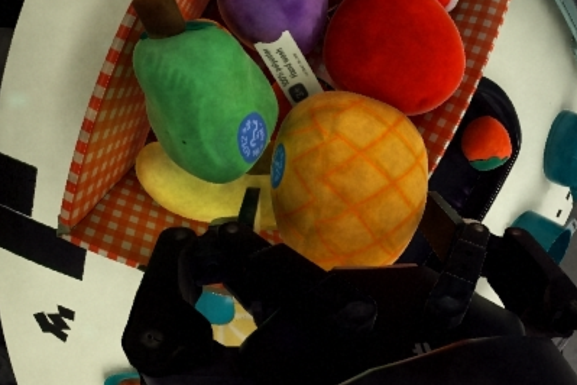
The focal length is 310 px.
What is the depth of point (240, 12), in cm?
14.1
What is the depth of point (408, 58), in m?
0.127
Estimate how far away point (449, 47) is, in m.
0.125
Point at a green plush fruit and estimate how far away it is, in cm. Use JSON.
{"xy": [211, 77], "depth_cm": 10.4}
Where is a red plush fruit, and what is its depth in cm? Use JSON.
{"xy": [375, 44], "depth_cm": 13.1}
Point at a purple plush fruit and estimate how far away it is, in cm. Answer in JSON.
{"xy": [250, 3], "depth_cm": 13.7}
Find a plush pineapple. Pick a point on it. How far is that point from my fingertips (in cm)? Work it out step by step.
Where the fingertips would meet: at (340, 196), depth ≈ 17.0 cm
Plush pineapple: at (337, 191), depth ≈ 12.6 cm
Forward = object depth − fingertip depth = 12.6 − 17.0 = -4.4 cm
Right of the fingertips ≈ -1.0 cm
Down from the fingertips ≈ -0.7 cm
Straight-line distance = √(forward² + right² + down²) = √((-4.4)² + (-1.0)² + (-0.7)²) = 4.6 cm
